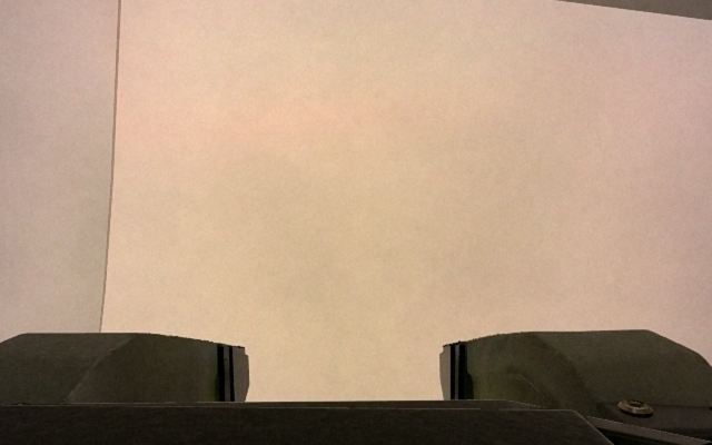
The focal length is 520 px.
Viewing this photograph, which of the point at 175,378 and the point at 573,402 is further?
the point at 175,378

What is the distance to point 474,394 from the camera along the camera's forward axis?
12.2cm

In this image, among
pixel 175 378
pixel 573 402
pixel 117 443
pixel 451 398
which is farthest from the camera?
pixel 451 398

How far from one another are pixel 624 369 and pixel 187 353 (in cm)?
8.0

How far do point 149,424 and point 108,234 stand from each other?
61.9 cm

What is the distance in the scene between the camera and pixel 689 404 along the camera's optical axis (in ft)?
0.216

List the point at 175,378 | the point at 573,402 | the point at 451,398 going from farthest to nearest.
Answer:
the point at 451,398 → the point at 175,378 → the point at 573,402

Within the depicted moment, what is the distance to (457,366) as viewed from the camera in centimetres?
12.4

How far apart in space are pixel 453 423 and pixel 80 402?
0.217ft

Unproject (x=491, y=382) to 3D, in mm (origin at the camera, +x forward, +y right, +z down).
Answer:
(105, 27, 32)

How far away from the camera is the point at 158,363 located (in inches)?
3.71

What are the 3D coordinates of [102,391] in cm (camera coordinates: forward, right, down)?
(7.6, -3.7, 2.4)

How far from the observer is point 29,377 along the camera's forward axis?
7.2cm

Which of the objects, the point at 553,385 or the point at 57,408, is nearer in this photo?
the point at 57,408

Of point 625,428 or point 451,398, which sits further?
point 451,398

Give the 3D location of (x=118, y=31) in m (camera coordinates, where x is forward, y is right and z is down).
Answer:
(0.552, -0.251, -0.201)

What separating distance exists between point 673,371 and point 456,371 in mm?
59

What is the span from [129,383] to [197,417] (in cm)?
7.1

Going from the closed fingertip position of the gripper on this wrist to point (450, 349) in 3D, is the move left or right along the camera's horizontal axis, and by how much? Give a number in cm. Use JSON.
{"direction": "right", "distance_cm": 2.6}

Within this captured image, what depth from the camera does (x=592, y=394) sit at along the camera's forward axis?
2.68 inches

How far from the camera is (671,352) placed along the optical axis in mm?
76

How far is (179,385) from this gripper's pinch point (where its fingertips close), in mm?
49

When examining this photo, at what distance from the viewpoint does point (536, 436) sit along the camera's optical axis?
21 millimetres

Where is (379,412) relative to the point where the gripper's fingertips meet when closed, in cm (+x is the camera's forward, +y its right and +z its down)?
(-11.6, 0.4, -3.3)

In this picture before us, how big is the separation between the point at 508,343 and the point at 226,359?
67 mm

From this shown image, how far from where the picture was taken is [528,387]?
0.282ft
